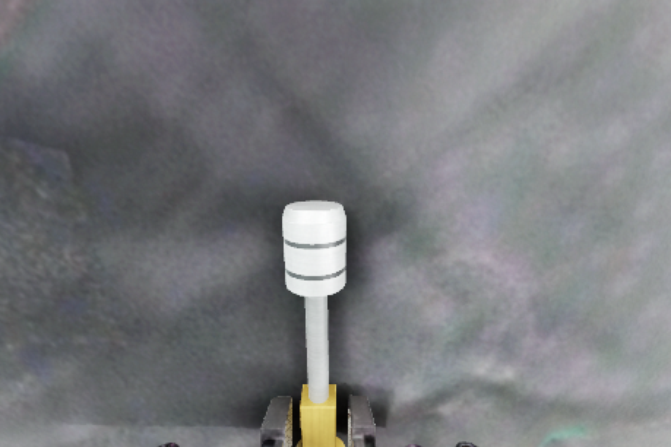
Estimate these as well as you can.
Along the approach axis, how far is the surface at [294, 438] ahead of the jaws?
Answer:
0.008m.
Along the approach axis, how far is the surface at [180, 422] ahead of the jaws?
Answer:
0.007m.
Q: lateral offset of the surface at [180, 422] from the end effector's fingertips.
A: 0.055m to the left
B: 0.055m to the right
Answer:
A
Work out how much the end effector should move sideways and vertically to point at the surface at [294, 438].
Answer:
0.010m to the left, 0.012m down.
